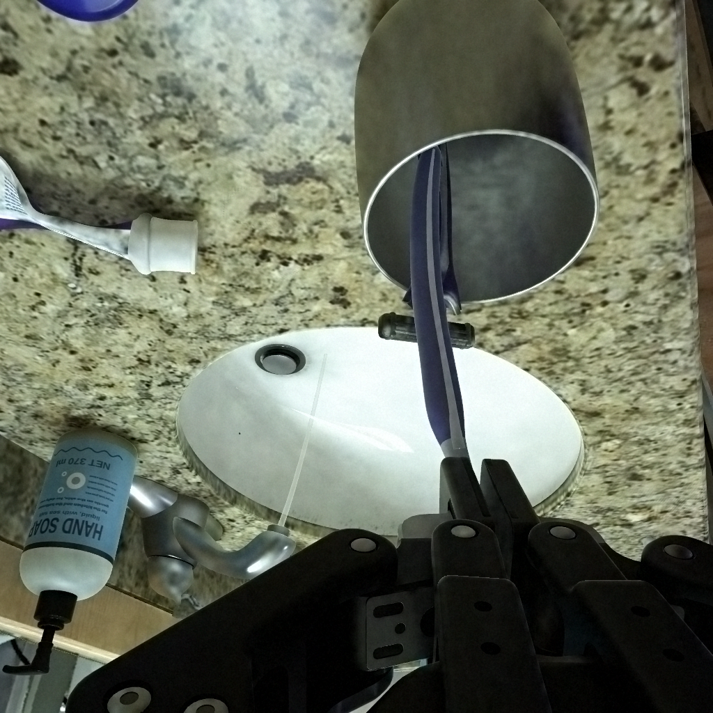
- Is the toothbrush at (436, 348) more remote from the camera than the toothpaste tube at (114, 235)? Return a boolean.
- false
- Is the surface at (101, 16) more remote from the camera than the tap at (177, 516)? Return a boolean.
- false
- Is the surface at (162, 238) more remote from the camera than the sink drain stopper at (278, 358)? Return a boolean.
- false
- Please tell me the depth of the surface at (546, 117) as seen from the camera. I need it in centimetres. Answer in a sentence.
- Looking through the camera, the surface at (546, 117) is about 20.4 cm away.
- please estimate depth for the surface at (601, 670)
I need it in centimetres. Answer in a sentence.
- From the lens, the surface at (601, 670) is about 9.2 cm away.
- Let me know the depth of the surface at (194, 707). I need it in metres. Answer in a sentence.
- The estimated depth of the surface at (194, 707) from the camera is 0.080 m.
